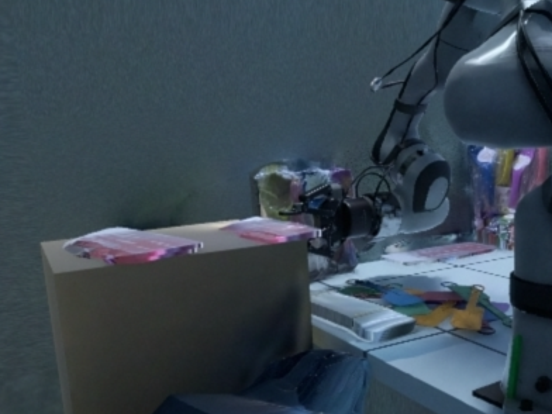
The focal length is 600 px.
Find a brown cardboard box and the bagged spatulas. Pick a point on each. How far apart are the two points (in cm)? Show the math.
Brown cardboard box: at (238, 287), depth ≈ 87.3 cm
Bagged spatulas: at (287, 231), depth ≈ 94.3 cm
Difference across the image ≈ 10.8 cm
Depth difference = 94.3 - 87.3 = 7.0 cm
Straight-line distance = sqrt(difference across the image^2 + depth difference^2) = sqrt(10.8^2 + 7.0^2) = 12.9 cm
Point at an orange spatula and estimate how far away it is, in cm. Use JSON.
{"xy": [475, 318], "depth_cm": 93.6}
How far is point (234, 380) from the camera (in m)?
0.887
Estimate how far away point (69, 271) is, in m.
0.764
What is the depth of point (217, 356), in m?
0.870
